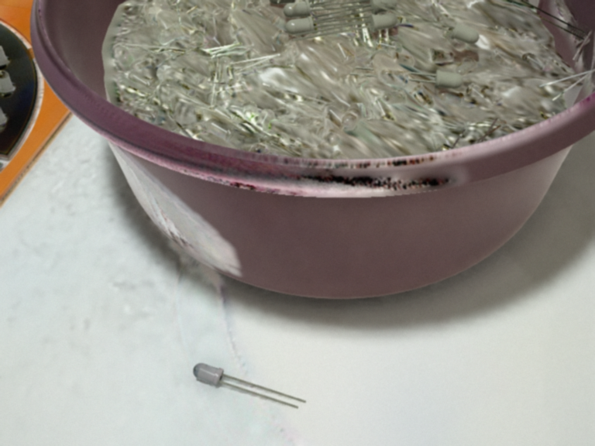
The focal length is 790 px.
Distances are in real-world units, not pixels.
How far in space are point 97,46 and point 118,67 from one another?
0.03m

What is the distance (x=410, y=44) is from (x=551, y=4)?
0.228ft

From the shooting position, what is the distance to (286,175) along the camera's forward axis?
191mm

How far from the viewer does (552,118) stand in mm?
197

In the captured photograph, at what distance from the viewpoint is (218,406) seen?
23.4 cm

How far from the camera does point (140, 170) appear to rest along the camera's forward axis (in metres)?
0.23

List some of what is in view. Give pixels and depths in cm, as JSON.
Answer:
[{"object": "purple bowl", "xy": [317, 224], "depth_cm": 21.5}]

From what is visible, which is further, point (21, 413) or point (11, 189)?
point (11, 189)

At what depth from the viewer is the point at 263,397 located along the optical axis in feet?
0.77

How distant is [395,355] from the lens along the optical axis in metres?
0.24

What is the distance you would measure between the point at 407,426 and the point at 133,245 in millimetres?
115

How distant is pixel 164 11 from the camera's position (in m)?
0.27

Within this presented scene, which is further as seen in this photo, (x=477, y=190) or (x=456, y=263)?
(x=456, y=263)

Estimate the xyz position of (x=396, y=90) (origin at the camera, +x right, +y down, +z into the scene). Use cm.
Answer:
(3.1, -4.1, 24.5)

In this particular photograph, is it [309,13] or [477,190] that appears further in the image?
[309,13]

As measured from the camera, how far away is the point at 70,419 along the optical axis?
0.23m

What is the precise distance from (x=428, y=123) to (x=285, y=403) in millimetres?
95

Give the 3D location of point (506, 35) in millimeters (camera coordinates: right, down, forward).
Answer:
(71, -64, 268)
